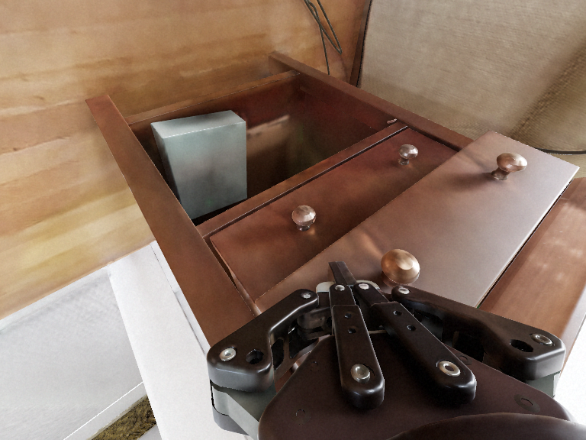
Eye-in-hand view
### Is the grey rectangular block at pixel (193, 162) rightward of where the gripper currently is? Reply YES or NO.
NO

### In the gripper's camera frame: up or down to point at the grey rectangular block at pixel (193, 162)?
up

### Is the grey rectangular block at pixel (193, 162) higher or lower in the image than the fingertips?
higher

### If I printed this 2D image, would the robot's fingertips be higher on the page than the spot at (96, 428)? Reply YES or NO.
YES

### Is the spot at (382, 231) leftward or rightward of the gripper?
right

